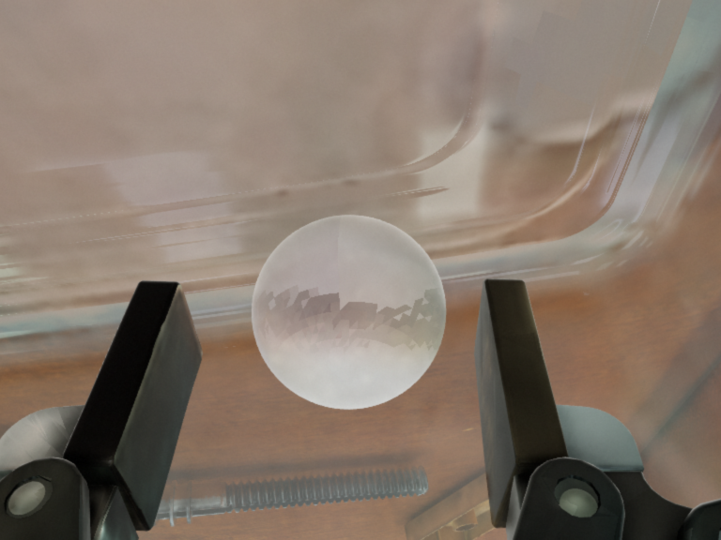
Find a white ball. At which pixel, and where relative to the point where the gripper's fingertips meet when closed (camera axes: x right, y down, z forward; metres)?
(375, 335), offset (0.006, 0.004, -0.022)

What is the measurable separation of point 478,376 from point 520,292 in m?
0.020

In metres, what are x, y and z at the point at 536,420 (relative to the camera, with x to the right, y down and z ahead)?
(0.025, 0.021, 0.087)

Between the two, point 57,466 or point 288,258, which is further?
point 288,258

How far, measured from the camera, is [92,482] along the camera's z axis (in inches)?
3.56

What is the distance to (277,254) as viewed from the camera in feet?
0.359

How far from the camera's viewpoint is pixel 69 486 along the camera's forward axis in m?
0.081

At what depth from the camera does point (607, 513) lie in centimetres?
7.4

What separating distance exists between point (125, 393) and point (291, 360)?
1.00 inches

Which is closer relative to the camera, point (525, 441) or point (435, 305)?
point (525, 441)

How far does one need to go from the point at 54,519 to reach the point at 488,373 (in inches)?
2.59

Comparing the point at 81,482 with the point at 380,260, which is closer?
the point at 81,482

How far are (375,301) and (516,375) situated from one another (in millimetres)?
25

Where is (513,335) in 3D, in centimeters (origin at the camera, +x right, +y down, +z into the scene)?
(2.5, 1.1, 10.0)

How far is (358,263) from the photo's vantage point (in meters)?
0.102

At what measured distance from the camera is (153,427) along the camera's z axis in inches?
3.99

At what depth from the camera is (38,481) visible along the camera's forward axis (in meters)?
0.082

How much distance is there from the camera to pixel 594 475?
78 millimetres
